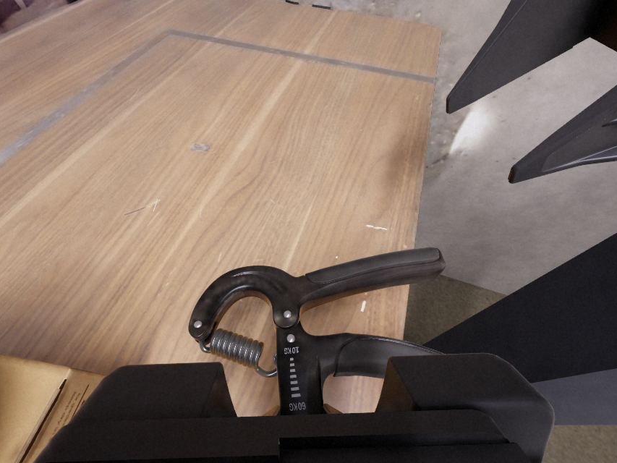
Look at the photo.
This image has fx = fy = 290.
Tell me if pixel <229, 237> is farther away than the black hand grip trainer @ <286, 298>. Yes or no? yes
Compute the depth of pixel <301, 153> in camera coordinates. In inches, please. Estimated at 13.9 inches.
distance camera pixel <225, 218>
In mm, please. I'd estimate 289 millimeters.
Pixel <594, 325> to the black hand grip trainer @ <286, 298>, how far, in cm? About 37.7 centimeters.
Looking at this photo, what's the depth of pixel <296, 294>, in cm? 16.3 centimeters or so.
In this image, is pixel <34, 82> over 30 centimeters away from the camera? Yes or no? yes
